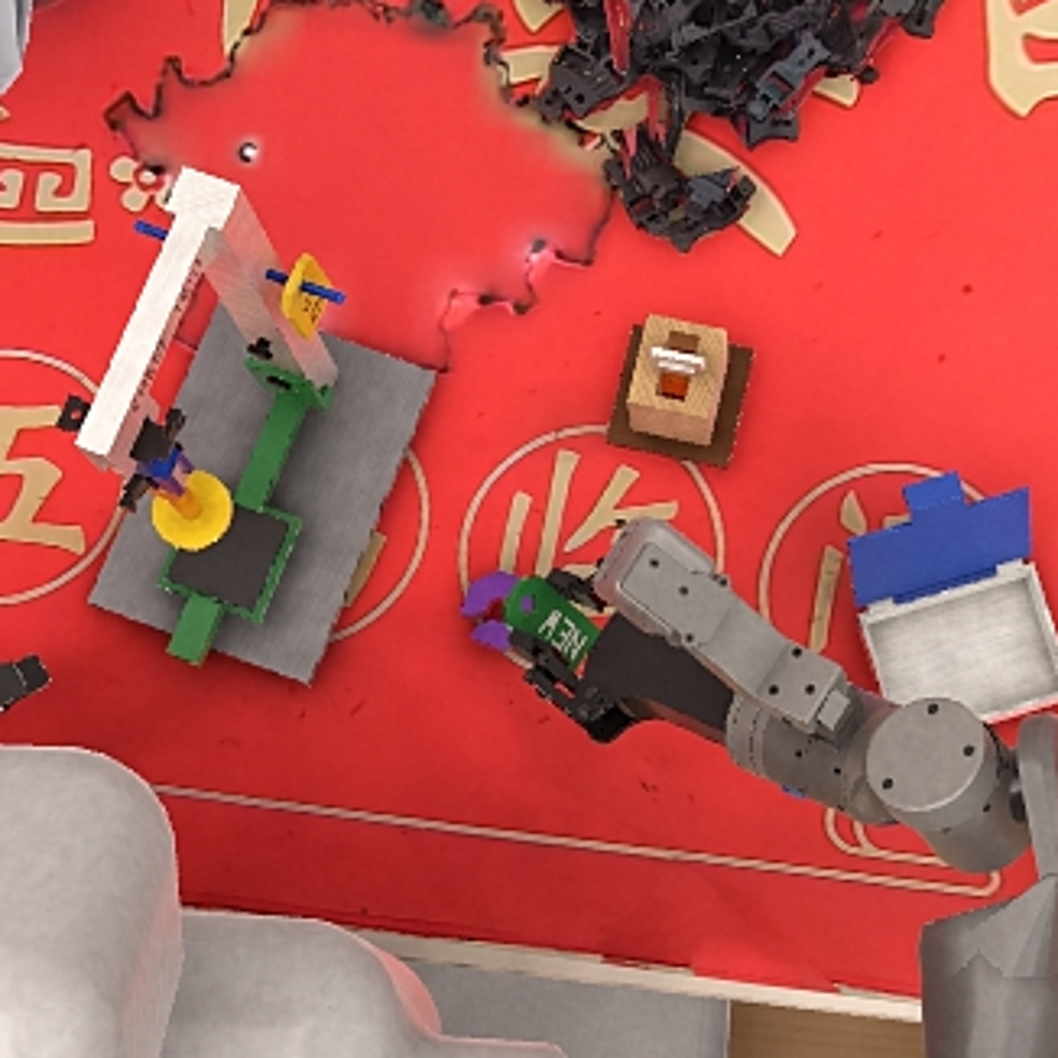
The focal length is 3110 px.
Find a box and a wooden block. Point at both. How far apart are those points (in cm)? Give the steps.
Box: at (929, 647), depth ≈ 171.1 cm
Wooden block: at (715, 433), depth ≈ 174.2 cm
Offset in the image plane ≈ 16.5 cm
Depth offset = 174.2 − 171.1 = 3.1 cm
Straight-line distance = √(offset in the image plane² + depth offset²) = √(16.5² + 3.1²) = 16.8 cm
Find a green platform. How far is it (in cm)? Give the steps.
Location: (196, 572)
Opposite edges: (186, 661), (299, 376)
Size in pixels = √((299 − 186)² + (661 − 376)²) = 307 px
Actual size ≈ 16.5 cm
Distance = focal length × actual size ÷ size in pixels = 3110 × 16.5 ÷ 307 = 167.1 cm
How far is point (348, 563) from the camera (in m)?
1.71
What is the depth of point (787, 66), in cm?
179.3
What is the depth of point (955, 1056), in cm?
136.5
